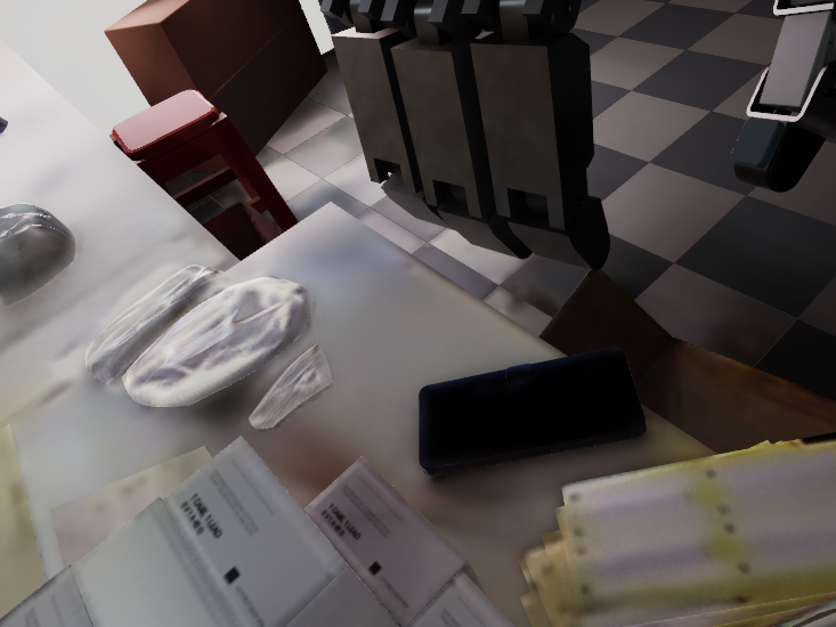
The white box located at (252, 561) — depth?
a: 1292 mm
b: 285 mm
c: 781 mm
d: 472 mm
b
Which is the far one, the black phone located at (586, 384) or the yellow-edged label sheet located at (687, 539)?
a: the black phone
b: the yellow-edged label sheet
a
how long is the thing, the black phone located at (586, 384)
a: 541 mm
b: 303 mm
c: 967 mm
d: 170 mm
d
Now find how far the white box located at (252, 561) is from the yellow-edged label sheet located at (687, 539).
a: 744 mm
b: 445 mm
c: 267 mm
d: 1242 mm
c
